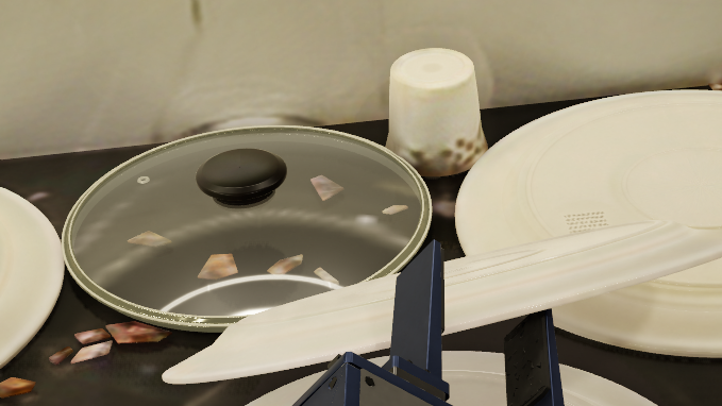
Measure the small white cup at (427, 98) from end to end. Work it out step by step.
True span ≈ 8.8 cm
Edges: (419, 50), (441, 176)
Span in pixels = √((441 - 419)² + (176 - 50)²) = 128 px
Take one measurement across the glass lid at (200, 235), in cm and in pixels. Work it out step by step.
True span ≈ 23.7 cm
Edges: (73, 278), (410, 165)
Span in pixels = √((410 - 73)² + (278 - 165)²) = 355 px
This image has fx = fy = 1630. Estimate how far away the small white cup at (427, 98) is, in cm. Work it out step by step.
Distance from the camera = focal length × true span / span in pixels = 1630 × 8.8 / 128 = 112.1 cm
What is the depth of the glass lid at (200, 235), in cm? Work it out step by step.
Distance from the camera = focal length × true span / span in pixels = 1630 × 23.7 / 355 = 108.8 cm
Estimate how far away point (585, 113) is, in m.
1.132
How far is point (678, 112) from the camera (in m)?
1.107
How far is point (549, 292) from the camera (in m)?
0.692
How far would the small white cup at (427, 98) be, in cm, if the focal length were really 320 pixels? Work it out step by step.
Distance from the camera = focal length × true span / span in pixels = 320 × 8.8 / 128 = 22.0 cm
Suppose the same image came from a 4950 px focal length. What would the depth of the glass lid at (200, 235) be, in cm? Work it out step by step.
Distance from the camera = focal length × true span / span in pixels = 4950 × 23.7 / 355 = 330.5 cm
